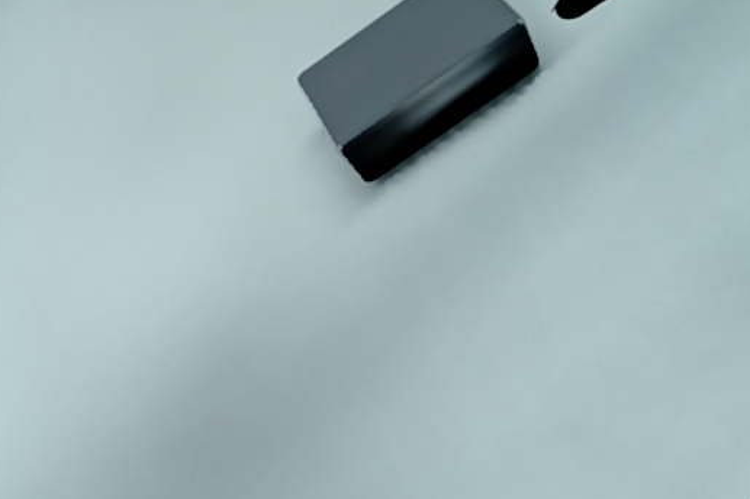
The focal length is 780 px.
Q: Looking at this picture, how long is the small grey box at (401, 87)? In inches, please. No need to be exact. Write numbers in words.
A: Four inches.
Q: Before the grasp: does the small grey box at (401, 87) fit within a 5 inches grip aperture?
A: Yep.
Q: What is the distance between the camera and the small grey box at (401, 87)? In inches, please. No need to be exact. Write numbers in words.
A: Thirteen inches.
